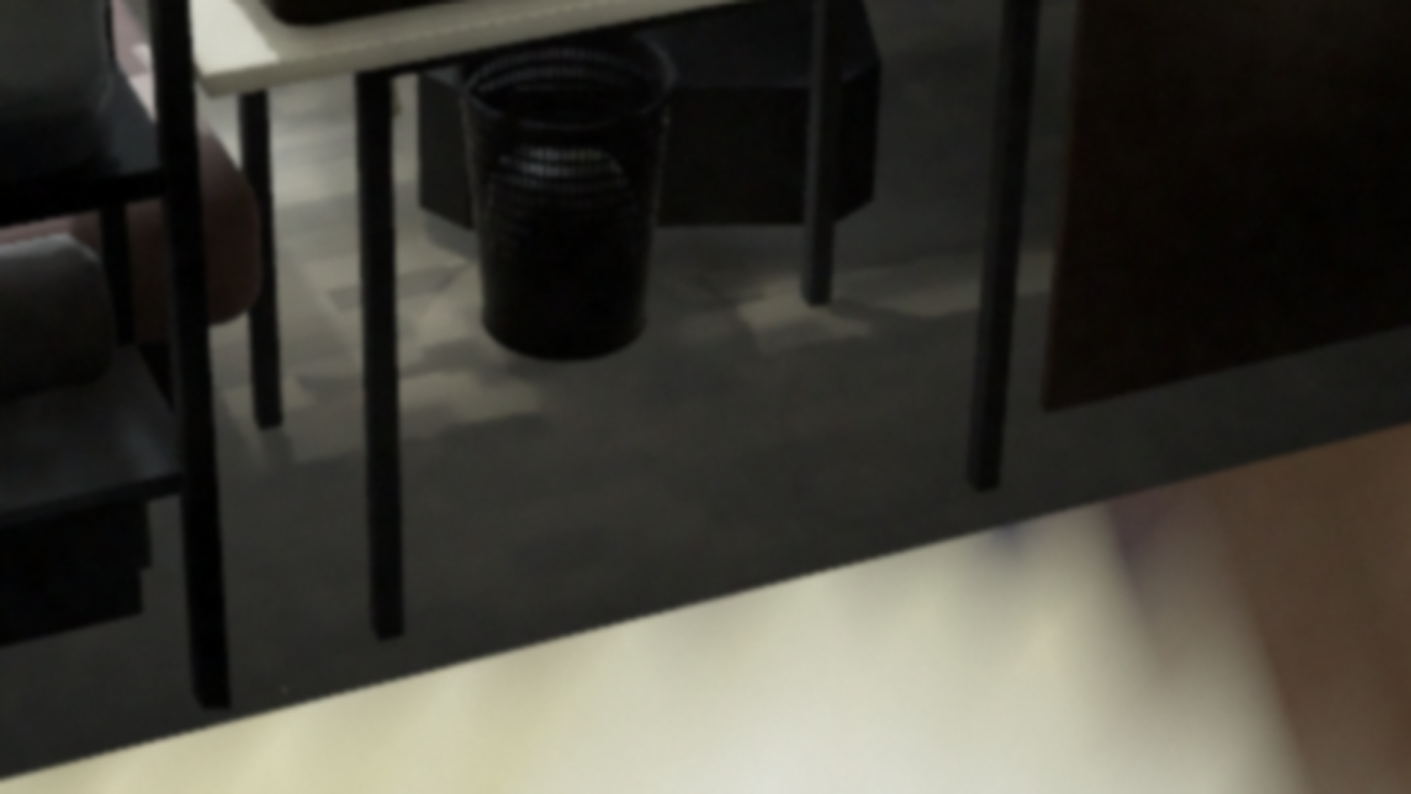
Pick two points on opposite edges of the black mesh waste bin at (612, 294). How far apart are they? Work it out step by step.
Physical size ≈ 23.3 cm
Opposite edges: (472, 213), (658, 190)
Apparent size = sqrt((658 - 472)^2 + (213 - 190)^2) = 187 px
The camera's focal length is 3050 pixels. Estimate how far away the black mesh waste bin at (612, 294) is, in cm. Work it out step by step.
Distance = focal length * physical size / apparent size = 3050 * 23.3 / 187 = 380.0 cm
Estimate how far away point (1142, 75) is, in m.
3.526
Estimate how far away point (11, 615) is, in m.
3.310
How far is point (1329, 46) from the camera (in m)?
3.612
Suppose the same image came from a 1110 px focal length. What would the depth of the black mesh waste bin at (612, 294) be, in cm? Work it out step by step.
Distance = focal length * physical size / apparent size = 1110 * 23.3 / 187 = 138.3 cm
